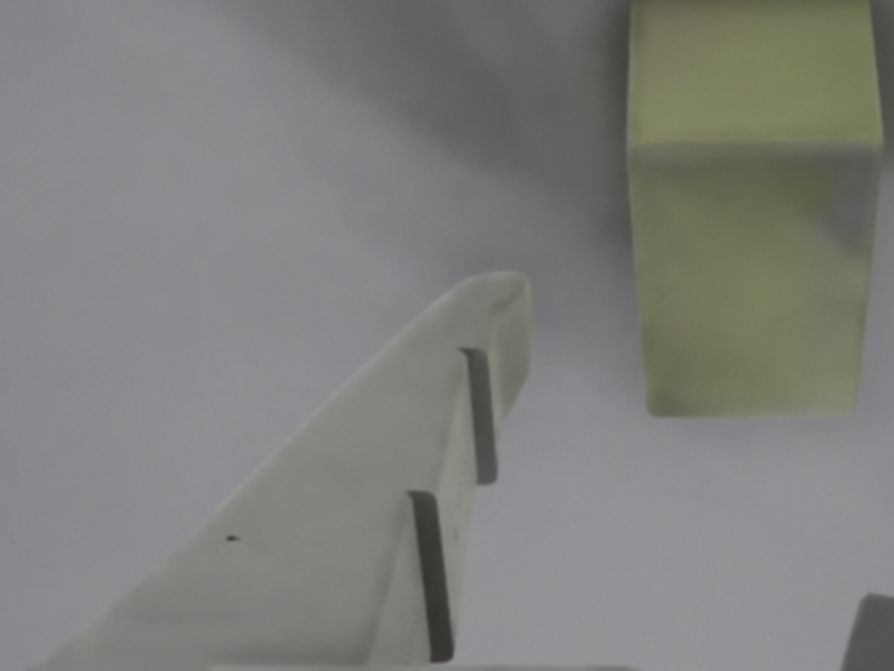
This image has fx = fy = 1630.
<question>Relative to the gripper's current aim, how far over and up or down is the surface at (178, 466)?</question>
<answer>Left 6.3cm; down 4.9cm.</answer>
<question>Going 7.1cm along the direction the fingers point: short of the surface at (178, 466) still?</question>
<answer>No.</answer>
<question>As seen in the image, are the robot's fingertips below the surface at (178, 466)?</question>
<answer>No.</answer>
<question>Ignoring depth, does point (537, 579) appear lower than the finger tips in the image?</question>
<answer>Yes.</answer>
